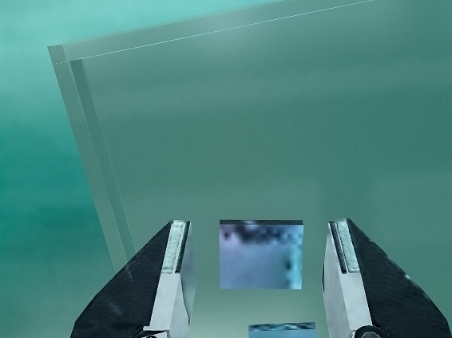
Which direction, left or right, aligns the end effector with the point at (27, 158)? Use a full sentence.
The side of the gripper that the point at (27, 158) is on is the left.

How much farther forward along the tool axis is the point at (10, 141) than the fingertips? Round it. Use a full sentence.
The axial distance from the jaws to the point at (10, 141) is 5 centimetres.

Along the gripper's pointing direction, how far is the fingertip plane from the point at (27, 158)? Round it. Use a full sentence.
To be level with the point at (27, 158), the gripper must still advance 5 centimetres.

Estimate the distance between the fingertips and the point at (69, 238). Round it. Use a full sentence.
From the end effector fingertips to the point at (69, 238) it is 9 centimetres.

Give the horizontal offset in the image from the fingertips to the point at (10, 141). Round it. Use a full sentence.
I need to move sideways to line up with the point at (10, 141), and the move is 10 centimetres to the left.

